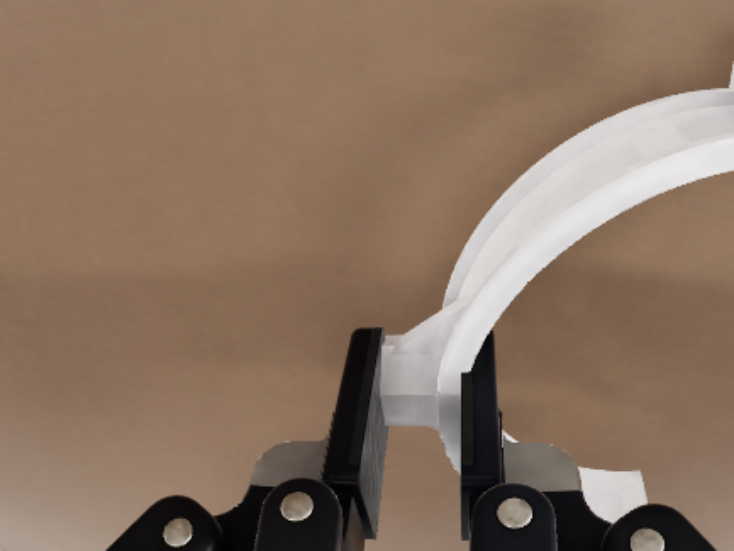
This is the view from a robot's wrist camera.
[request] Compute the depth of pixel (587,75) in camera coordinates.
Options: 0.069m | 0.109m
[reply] 0.109m
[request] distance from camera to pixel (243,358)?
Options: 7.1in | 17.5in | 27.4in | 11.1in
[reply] 7.1in
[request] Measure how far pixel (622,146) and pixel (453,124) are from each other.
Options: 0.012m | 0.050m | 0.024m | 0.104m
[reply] 0.050m
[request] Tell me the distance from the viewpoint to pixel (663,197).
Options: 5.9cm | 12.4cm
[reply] 12.4cm
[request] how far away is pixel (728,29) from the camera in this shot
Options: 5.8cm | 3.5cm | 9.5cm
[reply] 9.5cm
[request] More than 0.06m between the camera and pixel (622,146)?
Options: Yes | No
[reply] Yes
